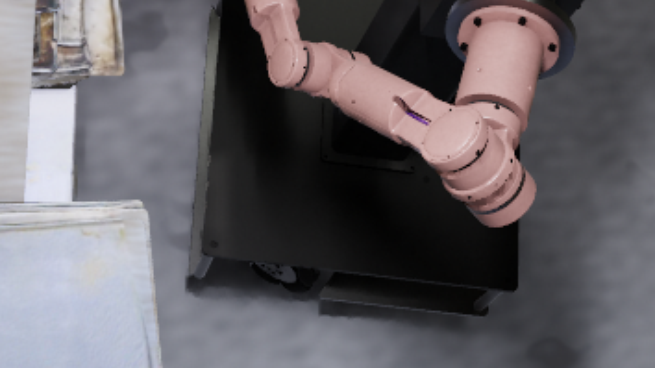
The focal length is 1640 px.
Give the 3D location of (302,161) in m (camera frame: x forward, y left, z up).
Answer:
(2.900, 0.044, 0.039)

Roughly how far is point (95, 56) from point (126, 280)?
0.337 m

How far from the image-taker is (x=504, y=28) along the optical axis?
205.9 centimetres

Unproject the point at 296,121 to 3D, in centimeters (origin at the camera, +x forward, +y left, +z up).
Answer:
(292.5, 5.5, 11.2)

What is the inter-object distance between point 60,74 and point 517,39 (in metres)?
0.644

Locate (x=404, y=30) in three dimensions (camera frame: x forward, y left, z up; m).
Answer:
(2.470, -0.115, 0.230)

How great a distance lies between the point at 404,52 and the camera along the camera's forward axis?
2.518 meters

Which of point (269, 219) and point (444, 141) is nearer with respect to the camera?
point (444, 141)

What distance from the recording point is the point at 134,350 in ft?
7.034

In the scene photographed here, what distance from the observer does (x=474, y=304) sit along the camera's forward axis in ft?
10.028

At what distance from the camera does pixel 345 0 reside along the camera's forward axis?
3.030 m

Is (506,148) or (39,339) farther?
(39,339)

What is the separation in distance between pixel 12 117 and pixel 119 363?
37.0 cm

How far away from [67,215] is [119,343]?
190 millimetres

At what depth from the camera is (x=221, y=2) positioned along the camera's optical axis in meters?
3.103

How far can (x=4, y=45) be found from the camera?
7.247 ft

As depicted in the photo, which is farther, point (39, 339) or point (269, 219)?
point (269, 219)

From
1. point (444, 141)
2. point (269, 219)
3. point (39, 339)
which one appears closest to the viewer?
point (444, 141)

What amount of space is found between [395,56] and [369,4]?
520 millimetres

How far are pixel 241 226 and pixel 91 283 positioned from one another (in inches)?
27.28

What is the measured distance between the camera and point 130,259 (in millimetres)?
2187

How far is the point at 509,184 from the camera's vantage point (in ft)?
6.512

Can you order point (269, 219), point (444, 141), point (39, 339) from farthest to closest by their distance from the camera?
point (269, 219) → point (39, 339) → point (444, 141)
